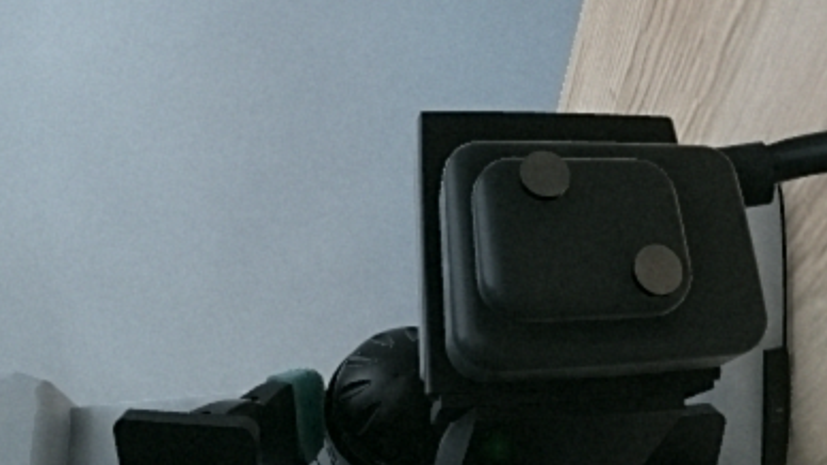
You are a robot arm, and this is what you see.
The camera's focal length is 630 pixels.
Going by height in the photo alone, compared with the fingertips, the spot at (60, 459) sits lower.
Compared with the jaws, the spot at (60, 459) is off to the left.
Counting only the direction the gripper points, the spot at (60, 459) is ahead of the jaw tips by 0.6 cm.
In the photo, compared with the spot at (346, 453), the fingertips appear higher.
